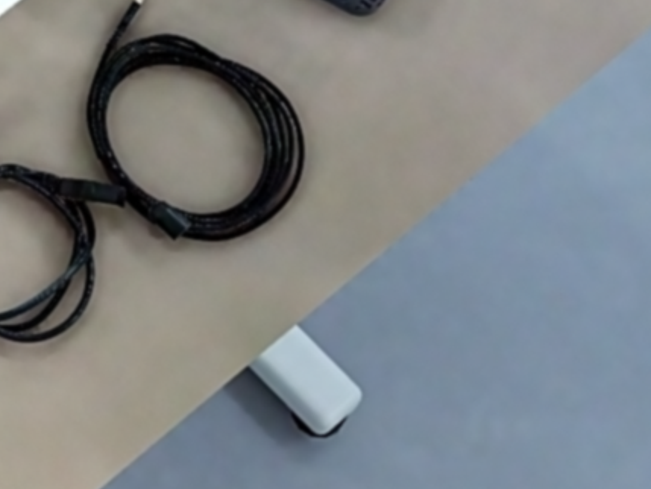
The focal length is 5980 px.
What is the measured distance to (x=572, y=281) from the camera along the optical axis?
564.9 centimetres

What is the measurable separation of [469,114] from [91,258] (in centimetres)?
35.0

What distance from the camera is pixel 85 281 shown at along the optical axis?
4459 millimetres

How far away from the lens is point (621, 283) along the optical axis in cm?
566.3

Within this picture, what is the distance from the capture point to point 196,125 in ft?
14.98

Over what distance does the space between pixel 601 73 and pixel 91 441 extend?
1.44m

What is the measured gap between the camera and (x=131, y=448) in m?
4.43

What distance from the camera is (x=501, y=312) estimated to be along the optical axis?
561.4 cm

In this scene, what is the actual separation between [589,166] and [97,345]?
1328 millimetres

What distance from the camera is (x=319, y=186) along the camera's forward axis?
457.3 cm

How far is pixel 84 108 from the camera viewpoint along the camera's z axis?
4.55 metres

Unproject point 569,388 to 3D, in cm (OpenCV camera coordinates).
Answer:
(22.8, 13.4, 559.7)

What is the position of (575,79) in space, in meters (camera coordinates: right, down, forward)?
(0.196, -0.129, 4.677)

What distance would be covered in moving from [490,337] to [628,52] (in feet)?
1.17

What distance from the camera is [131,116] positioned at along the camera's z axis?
455.5 cm

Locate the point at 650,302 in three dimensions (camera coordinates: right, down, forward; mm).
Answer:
(307, 55, 5662)
